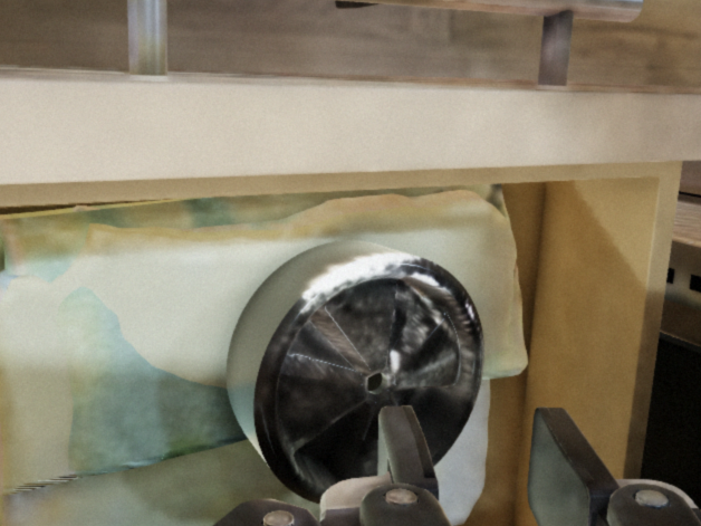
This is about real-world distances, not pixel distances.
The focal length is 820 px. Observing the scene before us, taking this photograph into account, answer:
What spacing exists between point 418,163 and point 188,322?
0.09 m

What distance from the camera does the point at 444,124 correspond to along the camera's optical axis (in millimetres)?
192

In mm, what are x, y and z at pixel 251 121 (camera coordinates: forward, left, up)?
(169, 20, 29)

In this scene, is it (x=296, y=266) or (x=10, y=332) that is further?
(x=296, y=266)

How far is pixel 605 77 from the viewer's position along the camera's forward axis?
4.280 ft

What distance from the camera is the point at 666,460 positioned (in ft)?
1.16

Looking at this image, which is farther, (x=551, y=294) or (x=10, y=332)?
(x=551, y=294)

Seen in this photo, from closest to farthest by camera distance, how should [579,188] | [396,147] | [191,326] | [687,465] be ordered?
[396,147]
[191,326]
[579,188]
[687,465]

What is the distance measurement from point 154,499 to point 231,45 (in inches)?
32.08

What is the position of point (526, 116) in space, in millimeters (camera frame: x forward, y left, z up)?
(203, -43, 36)

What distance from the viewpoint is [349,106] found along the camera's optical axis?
17.9 cm

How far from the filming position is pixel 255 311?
246mm

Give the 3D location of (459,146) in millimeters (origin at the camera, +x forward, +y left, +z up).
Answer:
(195, -26, 28)

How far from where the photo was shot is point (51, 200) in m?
0.18

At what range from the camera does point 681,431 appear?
1.133 ft

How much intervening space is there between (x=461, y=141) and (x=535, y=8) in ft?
0.24

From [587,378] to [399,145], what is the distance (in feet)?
0.55

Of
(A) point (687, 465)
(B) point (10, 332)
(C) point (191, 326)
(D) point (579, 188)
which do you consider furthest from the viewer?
(A) point (687, 465)

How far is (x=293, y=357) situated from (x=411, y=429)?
0.318 ft

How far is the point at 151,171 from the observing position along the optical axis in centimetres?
16.1

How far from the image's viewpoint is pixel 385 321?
0.25 metres

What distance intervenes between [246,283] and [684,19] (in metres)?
1.32

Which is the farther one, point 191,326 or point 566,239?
point 566,239
